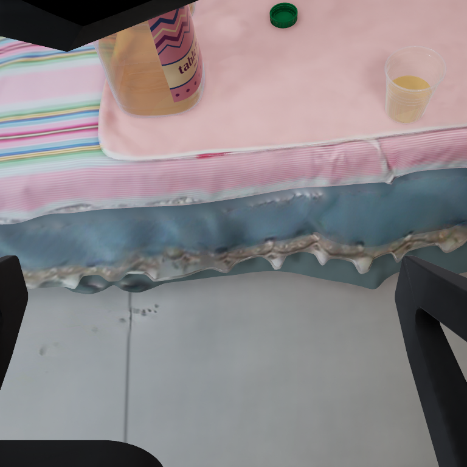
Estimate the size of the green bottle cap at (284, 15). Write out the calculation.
True size ≈ 4.0 cm
Edges: (269, 15), (297, 15)
Size in the image = 297 - 269 = 28 px
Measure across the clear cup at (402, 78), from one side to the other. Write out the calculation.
True size ≈ 6.3 cm
Edges: (384, 69), (432, 95)
Size in the image = √((432 - 384)² + (95 - 69)²) = 55 px
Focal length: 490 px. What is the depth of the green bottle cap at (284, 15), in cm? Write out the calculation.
Depth = focal length × true size / size in the image = 490 × 4.0 / 28 = 70.0 cm
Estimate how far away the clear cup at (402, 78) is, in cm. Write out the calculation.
Depth = focal length × true size / size in the image = 490 × 6.3 / 55 = 56.1 cm
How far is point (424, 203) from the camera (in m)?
0.713
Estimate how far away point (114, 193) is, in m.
0.662
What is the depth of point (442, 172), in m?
0.652
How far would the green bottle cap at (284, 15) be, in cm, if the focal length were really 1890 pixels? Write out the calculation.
Depth = focal length × true size / size in the image = 1890 × 4.0 / 28 = 270.0 cm
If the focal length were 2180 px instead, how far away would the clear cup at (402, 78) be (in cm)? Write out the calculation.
Depth = focal length × true size / size in the image = 2180 × 6.3 / 55 = 249.7 cm
